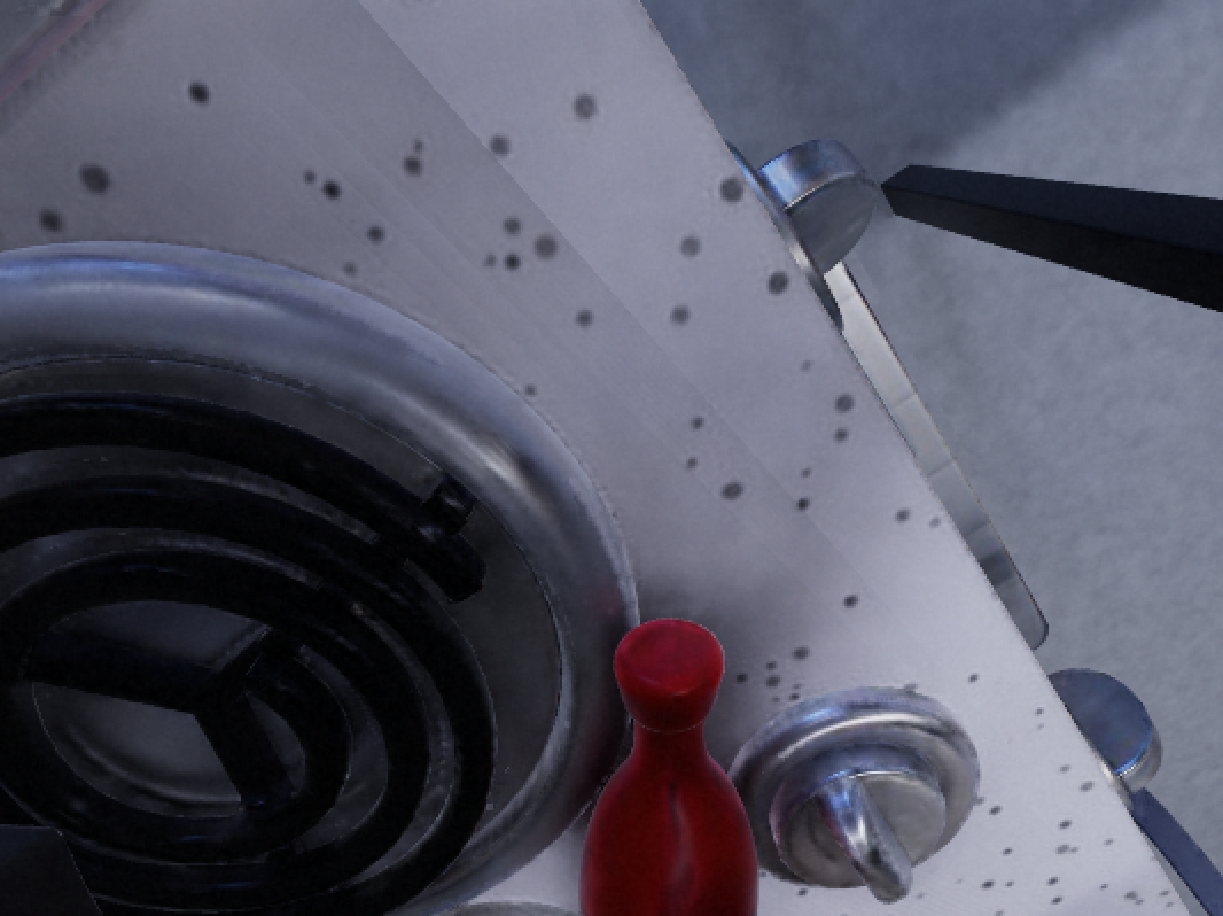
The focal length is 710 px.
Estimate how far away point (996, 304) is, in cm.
74.7
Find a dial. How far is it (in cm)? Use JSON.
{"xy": [818, 809], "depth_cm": 13.4}
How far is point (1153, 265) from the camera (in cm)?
35.0
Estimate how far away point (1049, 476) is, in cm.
84.4
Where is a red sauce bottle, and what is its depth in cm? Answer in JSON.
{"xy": [707, 857], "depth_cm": 11.5}
